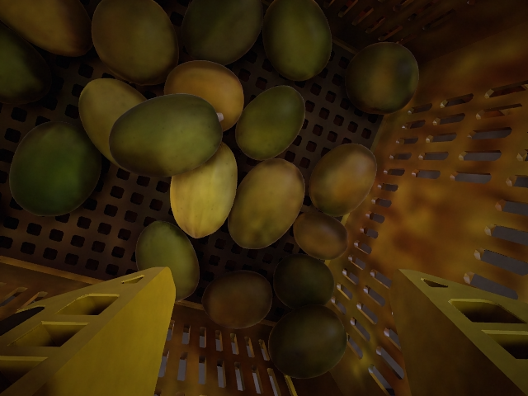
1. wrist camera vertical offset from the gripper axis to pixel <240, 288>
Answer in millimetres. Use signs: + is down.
+134
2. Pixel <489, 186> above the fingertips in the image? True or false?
True
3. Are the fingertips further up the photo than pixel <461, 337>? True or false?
True
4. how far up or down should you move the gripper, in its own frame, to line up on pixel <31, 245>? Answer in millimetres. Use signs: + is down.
+99
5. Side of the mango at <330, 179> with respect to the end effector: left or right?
right
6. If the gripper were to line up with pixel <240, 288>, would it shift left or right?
left
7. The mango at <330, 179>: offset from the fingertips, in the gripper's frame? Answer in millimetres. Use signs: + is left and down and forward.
-49, +45, +171
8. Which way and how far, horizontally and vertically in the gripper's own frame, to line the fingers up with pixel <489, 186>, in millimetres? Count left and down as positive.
-137, +12
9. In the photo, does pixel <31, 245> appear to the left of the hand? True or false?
True
